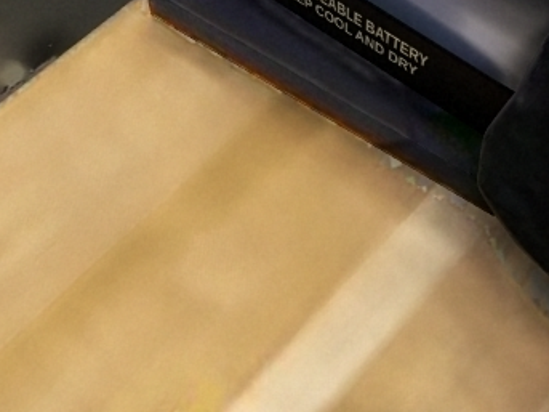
So how far away from us is the dark flat slab at pixel <346, 82> in this picture? Report lengths in m. Answer in a sentence.
Measured from the camera, the dark flat slab at pixel <346, 82> is 0.345 meters away.
Distance from the dark flat slab at pixel <346, 82> to the spot at <228, 247>? Report lengths in m. Answer in a sentence.
distance from the spot at <228, 247> to the dark flat slab at pixel <346, 82> is roughly 0.085 meters
please estimate depth for the spot at <416, 68>
Report lengths in m. Answer in a sentence.
The camera is separated from the spot at <416, 68> by 0.328 meters.
Along the viewing direction, how far away is the spot at <228, 247>? Report lengths in m. Answer in a sentence.
Looking through the camera, the spot at <228, 247> is about 0.329 meters away.
